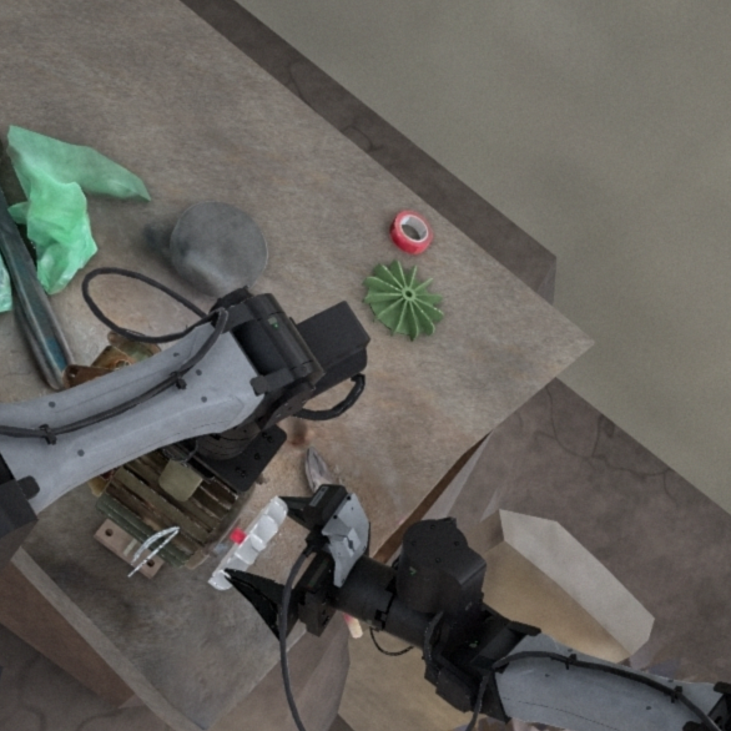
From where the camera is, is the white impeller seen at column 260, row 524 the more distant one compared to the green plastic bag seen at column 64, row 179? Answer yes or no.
No.
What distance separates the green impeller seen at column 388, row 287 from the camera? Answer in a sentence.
Relative to the camera, the green impeller seen at column 388, row 287 sits at a depth of 1.4 m.
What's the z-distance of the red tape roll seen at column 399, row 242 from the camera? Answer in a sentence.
The distance between the camera and the red tape roll seen at column 399, row 242 comes out to 1.5 m.
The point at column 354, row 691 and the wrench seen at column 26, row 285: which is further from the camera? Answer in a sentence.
Of the point at column 354, row 691 and the wrench seen at column 26, row 285, the more distant from the viewpoint is the point at column 354, row 691.
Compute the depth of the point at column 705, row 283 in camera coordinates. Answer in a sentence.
Relative to the camera, the point at column 705, row 283 sits at a depth of 2.4 m.
